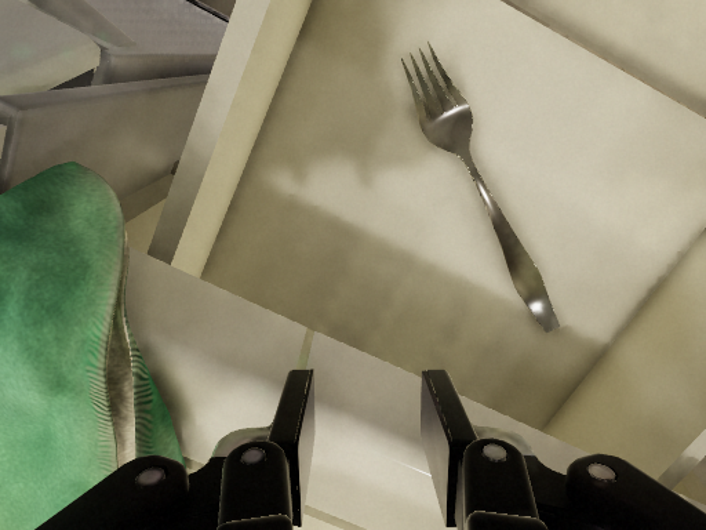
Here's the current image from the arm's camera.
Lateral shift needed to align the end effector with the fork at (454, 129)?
57 millimeters right, approximately.
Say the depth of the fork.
Close to 295 millimeters.
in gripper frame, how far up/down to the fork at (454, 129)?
In the gripper's frame, the vertical correction needed to align with the fork at (454, 129) is 80 millimeters up.
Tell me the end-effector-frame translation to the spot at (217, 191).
77 millimeters left, 47 millimeters up and 133 millimeters forward, relative to the hand.
